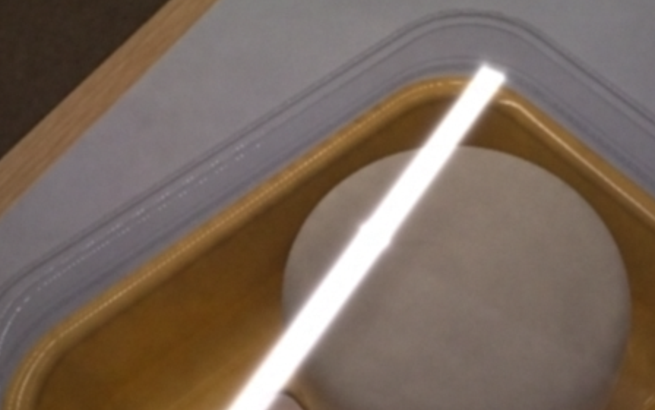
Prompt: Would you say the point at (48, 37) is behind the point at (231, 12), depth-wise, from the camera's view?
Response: Yes.

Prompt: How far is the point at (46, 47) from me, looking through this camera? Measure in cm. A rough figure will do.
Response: 110 cm.

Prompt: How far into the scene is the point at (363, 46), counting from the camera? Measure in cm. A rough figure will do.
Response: 25 cm.

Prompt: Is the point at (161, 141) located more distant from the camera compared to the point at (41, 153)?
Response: No.

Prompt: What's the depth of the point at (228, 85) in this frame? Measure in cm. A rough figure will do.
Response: 24 cm.

